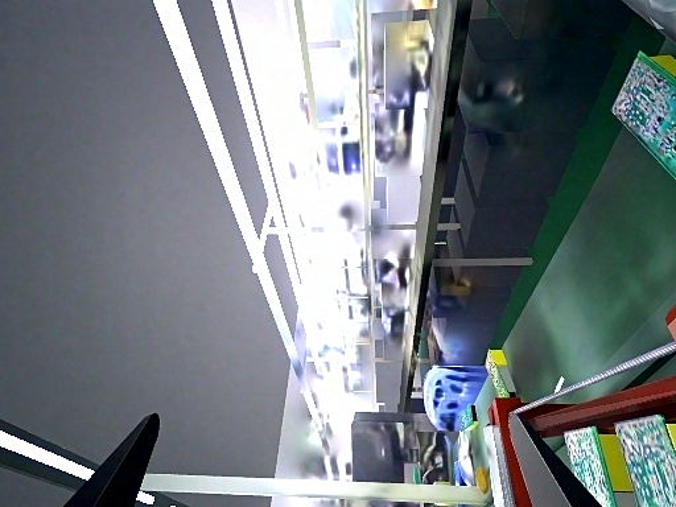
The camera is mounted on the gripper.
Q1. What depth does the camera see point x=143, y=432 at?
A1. Around 9 cm

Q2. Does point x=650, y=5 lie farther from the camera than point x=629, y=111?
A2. No

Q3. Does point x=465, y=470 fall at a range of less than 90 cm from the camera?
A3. No

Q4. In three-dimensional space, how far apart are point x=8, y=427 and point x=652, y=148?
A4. Around 136 cm

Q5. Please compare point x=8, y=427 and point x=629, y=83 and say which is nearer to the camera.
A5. Point x=629, y=83

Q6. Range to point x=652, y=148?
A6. Around 44 cm

